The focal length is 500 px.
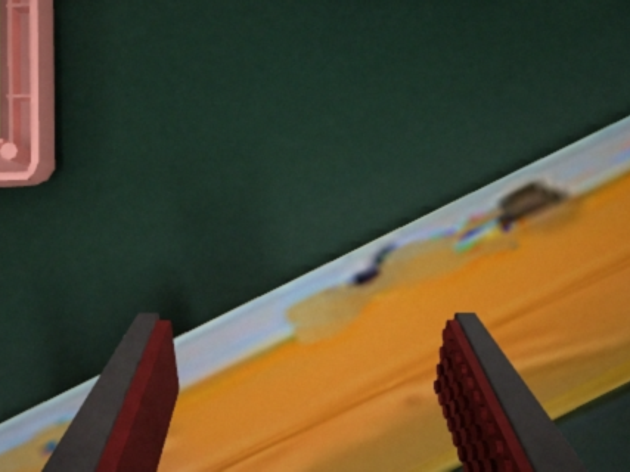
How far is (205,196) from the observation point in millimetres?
155

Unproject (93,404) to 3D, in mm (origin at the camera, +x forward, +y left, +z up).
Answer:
(88, 40, -30)

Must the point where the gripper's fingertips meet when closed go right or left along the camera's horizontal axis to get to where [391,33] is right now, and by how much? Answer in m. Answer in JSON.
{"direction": "right", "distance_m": 0.027}

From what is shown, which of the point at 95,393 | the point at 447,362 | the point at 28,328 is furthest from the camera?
the point at 28,328

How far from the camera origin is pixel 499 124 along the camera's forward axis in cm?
16.1

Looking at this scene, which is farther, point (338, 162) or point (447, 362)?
point (338, 162)

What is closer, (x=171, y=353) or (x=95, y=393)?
(x=95, y=393)

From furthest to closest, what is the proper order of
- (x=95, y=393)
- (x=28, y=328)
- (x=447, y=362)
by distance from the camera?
(x=28, y=328) → (x=447, y=362) → (x=95, y=393)

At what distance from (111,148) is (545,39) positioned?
14.1 cm

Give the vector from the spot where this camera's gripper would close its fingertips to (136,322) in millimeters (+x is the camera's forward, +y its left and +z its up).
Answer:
(-13, 38, 7)

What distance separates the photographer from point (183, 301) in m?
0.153

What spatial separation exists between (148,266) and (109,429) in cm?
7.5

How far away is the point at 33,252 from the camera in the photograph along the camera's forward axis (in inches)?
5.97

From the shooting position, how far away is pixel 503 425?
0.290 feet

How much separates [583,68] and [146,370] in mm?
157

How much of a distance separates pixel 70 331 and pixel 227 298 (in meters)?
0.050

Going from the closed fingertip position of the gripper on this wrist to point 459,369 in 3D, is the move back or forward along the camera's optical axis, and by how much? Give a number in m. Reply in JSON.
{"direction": "back", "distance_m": 0.018}

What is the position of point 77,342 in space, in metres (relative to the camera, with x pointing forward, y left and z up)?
(0.151, 0.073, -0.033)

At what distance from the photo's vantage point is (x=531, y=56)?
0.533 ft

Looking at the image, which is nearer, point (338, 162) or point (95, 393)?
point (95, 393)

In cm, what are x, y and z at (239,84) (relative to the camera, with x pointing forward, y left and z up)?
(15.7, 2.4, 4.8)

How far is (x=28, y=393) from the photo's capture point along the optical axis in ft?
0.490

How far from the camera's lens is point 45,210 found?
152 millimetres

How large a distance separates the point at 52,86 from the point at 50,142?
0.017 m

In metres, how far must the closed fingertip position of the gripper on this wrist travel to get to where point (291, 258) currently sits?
0.038

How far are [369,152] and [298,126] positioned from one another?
0.024 m

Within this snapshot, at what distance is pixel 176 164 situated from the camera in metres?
0.155
